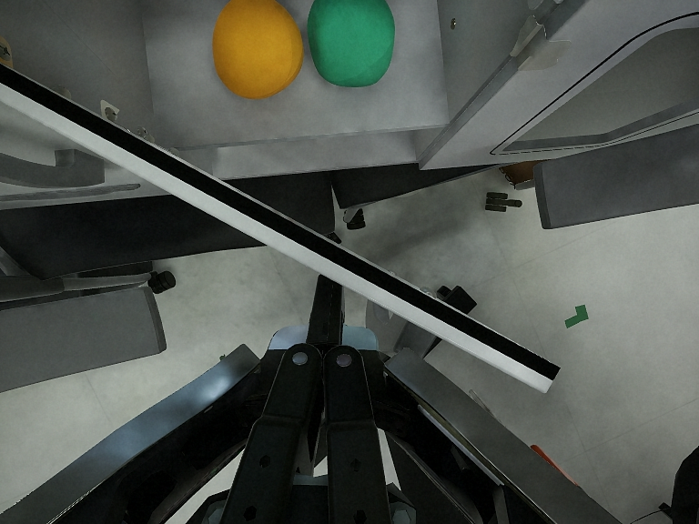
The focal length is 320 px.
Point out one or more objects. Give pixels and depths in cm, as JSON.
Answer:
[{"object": "green toy", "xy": [357, 44], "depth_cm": 21.1}, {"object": "cabinet door", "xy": [90, 133], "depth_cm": 8.8}, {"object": "yellow-orange toy", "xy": [245, 53], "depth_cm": 20.4}]

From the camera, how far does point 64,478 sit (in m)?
0.068

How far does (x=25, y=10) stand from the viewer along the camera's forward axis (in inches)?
5.96

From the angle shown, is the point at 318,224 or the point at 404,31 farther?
the point at 318,224

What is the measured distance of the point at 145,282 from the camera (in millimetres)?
874

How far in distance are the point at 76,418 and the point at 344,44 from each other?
1169mm

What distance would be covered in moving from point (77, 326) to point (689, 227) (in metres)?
1.404

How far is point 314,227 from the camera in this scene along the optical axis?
0.443 m

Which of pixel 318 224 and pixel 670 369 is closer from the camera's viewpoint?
pixel 318 224

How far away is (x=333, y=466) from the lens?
6.7 cm

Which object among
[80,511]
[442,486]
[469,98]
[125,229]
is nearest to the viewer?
[80,511]

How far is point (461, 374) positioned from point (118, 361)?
894 millimetres

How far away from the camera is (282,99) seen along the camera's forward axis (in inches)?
10.10

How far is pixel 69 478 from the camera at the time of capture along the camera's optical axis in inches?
2.66

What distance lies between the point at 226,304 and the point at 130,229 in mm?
500

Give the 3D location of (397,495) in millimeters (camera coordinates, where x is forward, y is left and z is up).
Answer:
(70, -10, -51)

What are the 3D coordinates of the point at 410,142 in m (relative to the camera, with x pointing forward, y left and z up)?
(0.370, -0.070, 0.139)

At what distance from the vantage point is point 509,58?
0.571 feet
